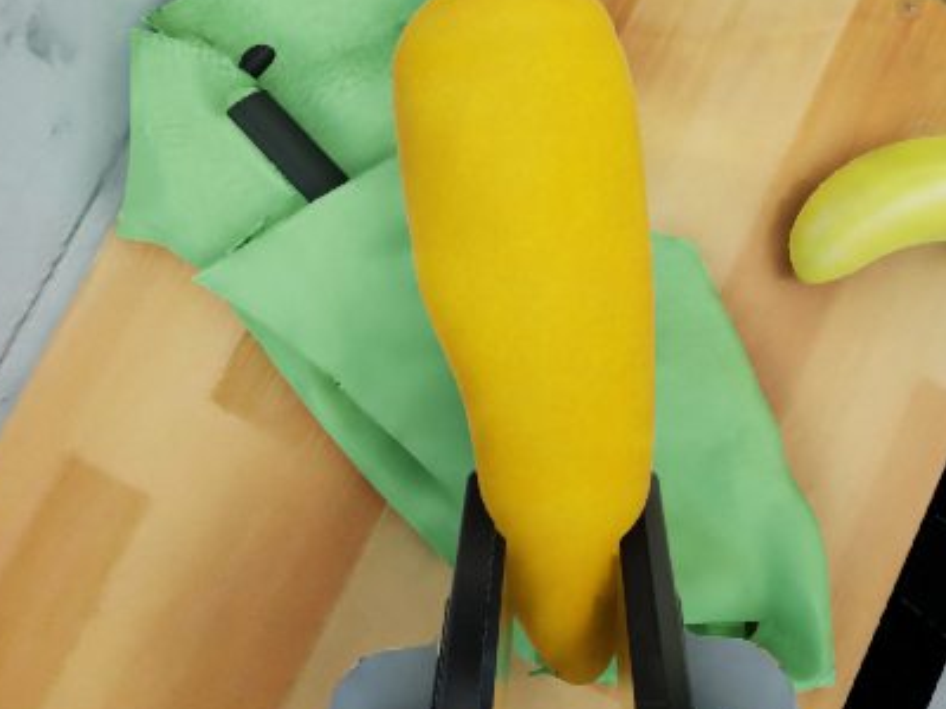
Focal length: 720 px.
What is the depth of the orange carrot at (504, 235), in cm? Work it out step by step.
Actual span ≈ 3.5 cm
Edges: (412, 239), (650, 231)
Span in the image = √((650 - 412)² + (239 - 231)²) = 238 px
Depth = focal length × actual span / span in the image = 720 × 3.5 / 238 = 10.6 cm
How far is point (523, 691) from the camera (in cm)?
19.6
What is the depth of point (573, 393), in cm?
9.5
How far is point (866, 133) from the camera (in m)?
0.211
